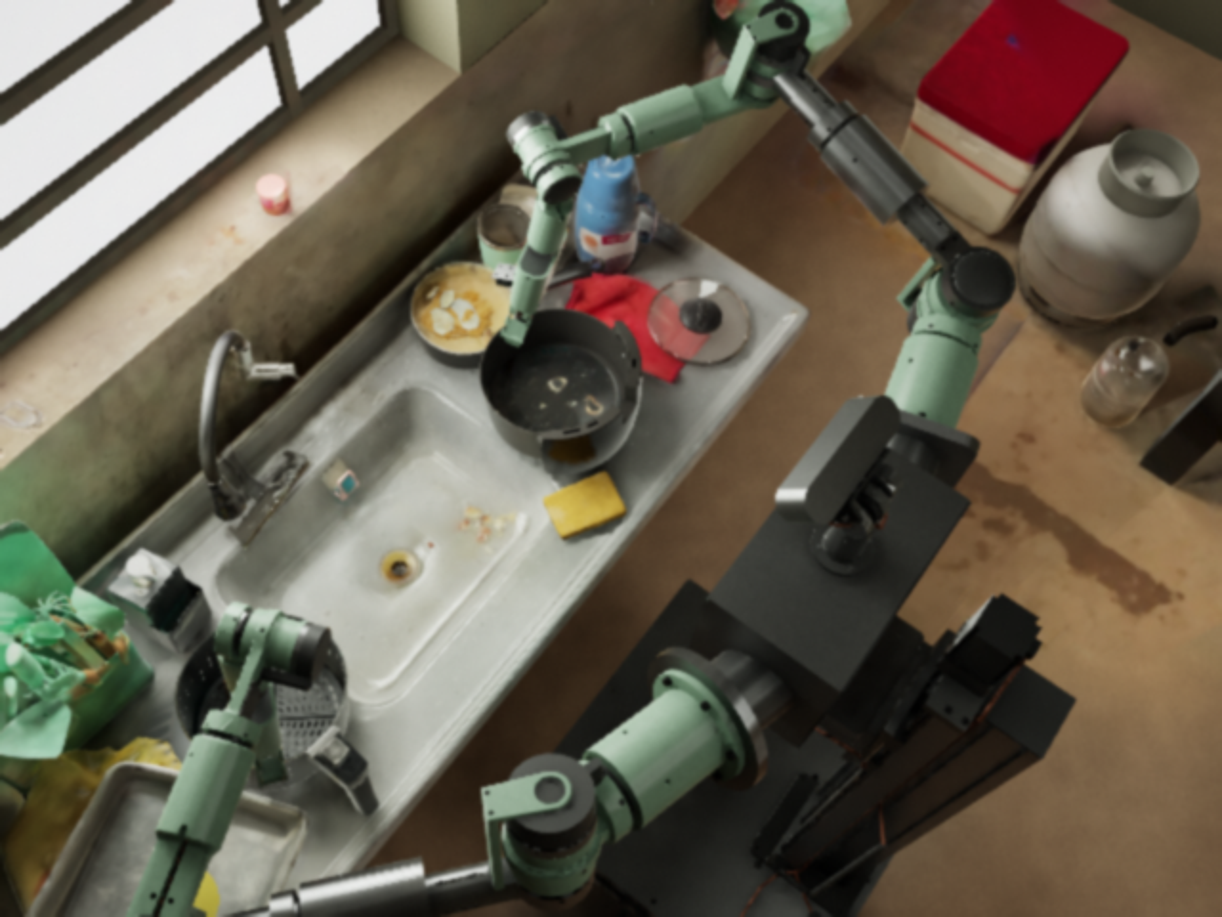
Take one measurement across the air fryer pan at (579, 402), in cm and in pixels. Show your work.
True span ≈ 26.7 cm
Edges: (560, 308), (560, 475)
Span in pixels = 475 − 308 = 167 px
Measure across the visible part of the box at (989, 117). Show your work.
True span ≈ 58.3 cm
Edges: (936, 198), (1065, 5)
Span in pixels = √((1065 − 936)² + (198 − 5)²) = 232 px
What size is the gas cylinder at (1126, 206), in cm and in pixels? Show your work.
True span ≈ 51.5 cm
Edges: (1044, 317), (1177, 139)
Span in pixels = √((1177 − 1044)² + (317 − 139)²) = 222 px
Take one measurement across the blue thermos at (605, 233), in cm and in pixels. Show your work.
True span ≈ 13.1 cm
Edges: (575, 233), (652, 233)
Span in pixels = 652 − 575 = 77 px
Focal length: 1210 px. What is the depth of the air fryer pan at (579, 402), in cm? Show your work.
Depth = focal length × true span / span in pixels = 1210 × 26.7 / 167 = 193.5 cm
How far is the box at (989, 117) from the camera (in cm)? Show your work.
Depth = focal length × true span / span in pixels = 1210 × 58.3 / 232 = 304.1 cm
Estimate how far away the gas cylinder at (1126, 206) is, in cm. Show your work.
Depth = focal length × true span / span in pixels = 1210 × 51.5 / 222 = 280.7 cm
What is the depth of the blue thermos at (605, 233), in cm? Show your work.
Depth = focal length × true span / span in pixels = 1210 × 13.1 / 77 = 205.9 cm
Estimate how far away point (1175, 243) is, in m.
2.79
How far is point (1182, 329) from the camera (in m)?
2.73
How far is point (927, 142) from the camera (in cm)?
313.3
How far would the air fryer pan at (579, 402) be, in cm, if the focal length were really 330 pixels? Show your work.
Depth = focal length × true span / span in pixels = 330 × 26.7 / 167 = 52.8 cm
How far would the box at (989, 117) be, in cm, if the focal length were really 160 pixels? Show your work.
Depth = focal length × true span / span in pixels = 160 × 58.3 / 232 = 40.2 cm
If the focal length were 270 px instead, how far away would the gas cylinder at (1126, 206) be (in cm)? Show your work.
Depth = focal length × true span / span in pixels = 270 × 51.5 / 222 = 62.6 cm
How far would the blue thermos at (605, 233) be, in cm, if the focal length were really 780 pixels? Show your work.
Depth = focal length × true span / span in pixels = 780 × 13.1 / 77 = 132.7 cm
